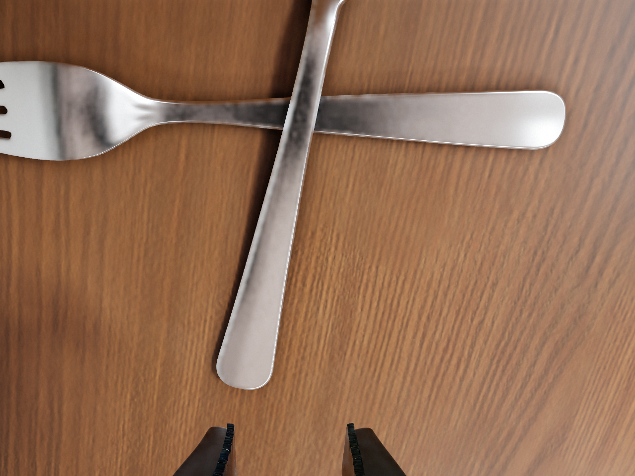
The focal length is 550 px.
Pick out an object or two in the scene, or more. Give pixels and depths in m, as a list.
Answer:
- silver fork (57, 105): 0.146 m

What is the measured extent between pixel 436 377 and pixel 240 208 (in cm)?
9.1

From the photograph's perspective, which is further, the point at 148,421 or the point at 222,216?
the point at 148,421

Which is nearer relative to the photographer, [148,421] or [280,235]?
[280,235]

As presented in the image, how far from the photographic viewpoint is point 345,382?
0.193 m

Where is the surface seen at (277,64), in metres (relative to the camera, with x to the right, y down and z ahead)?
(-0.012, -0.051, 0.160)

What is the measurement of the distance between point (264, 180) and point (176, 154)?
1.11 inches

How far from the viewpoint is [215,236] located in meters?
0.177

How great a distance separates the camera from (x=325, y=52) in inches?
5.91

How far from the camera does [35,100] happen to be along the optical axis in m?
0.146

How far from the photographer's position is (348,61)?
160 mm

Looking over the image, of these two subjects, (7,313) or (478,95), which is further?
(7,313)

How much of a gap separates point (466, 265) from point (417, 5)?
3.22 inches

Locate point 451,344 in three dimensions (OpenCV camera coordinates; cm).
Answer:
(4.6, 3.7, 18.9)

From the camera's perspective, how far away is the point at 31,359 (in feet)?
0.624

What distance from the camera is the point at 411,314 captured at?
0.608 feet

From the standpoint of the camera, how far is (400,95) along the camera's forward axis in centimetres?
15.8

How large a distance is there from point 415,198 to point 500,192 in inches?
1.05
